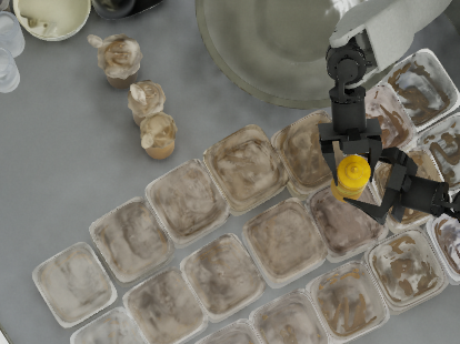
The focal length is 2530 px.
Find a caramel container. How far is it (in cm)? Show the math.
Location: (416, 264)
Edge pixels: (390, 236), (422, 300)
Size in the image = √((422 - 390)² + (300 - 236)²) = 72 px
Real size ≈ 12.6 cm
Distance = focal length · real size / size in the image = 2530 · 12.6 / 72 = 442.8 cm
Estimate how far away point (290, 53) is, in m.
4.642
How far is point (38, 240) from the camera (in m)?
4.619
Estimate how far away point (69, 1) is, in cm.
466.7
